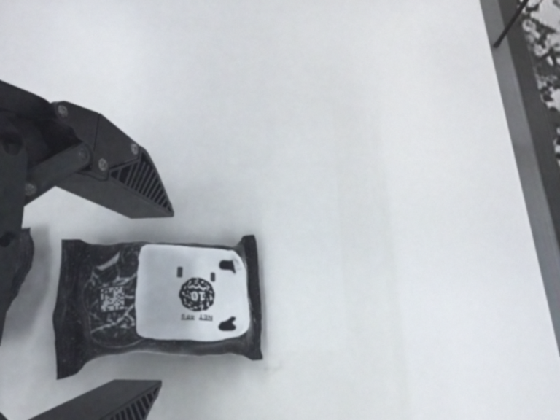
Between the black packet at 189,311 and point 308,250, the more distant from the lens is point 308,250.
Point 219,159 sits 10.5 inches from the camera.
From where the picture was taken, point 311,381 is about 9.3 inches away.
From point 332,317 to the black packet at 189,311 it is 4.5 inches.
